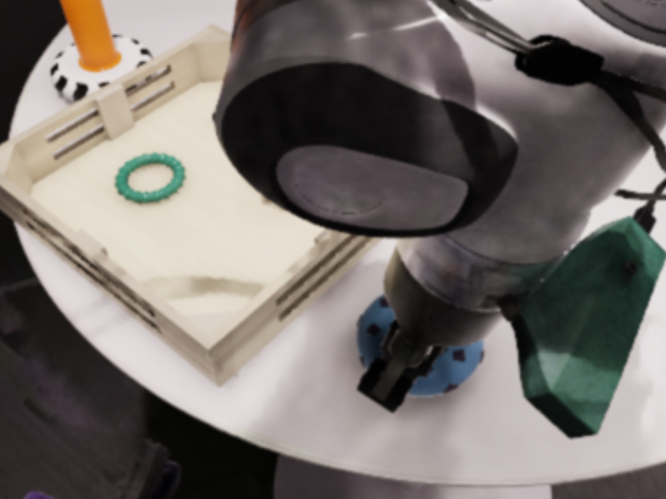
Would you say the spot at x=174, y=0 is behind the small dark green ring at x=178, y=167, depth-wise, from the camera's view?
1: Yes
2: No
1
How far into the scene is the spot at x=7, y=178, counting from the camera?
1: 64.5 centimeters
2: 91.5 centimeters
1
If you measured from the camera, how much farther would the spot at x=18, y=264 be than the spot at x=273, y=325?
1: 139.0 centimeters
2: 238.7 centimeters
1
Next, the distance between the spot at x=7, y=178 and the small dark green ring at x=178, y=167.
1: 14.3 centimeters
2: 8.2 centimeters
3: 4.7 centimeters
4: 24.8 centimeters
1
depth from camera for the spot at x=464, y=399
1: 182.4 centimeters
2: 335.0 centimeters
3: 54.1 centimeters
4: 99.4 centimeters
3
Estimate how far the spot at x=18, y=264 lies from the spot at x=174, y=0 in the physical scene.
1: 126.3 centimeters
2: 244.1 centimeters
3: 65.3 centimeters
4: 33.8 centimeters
1
